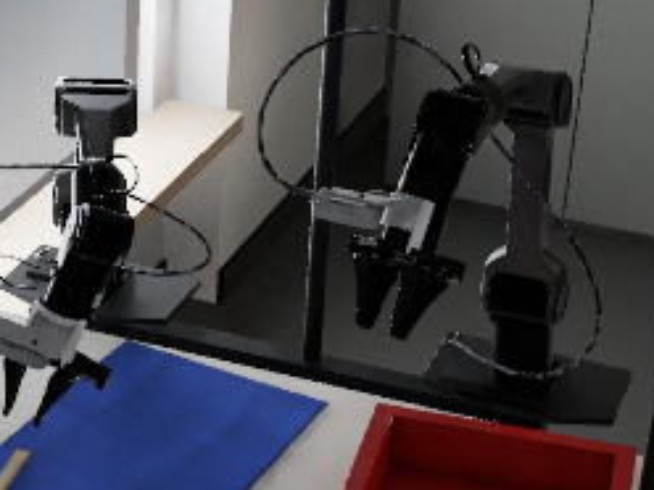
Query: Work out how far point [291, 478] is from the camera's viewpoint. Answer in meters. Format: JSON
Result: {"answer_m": 2.13}
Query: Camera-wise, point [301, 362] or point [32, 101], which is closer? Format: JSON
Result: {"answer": "point [301, 362]"}
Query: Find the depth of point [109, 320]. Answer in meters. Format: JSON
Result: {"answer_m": 2.47}
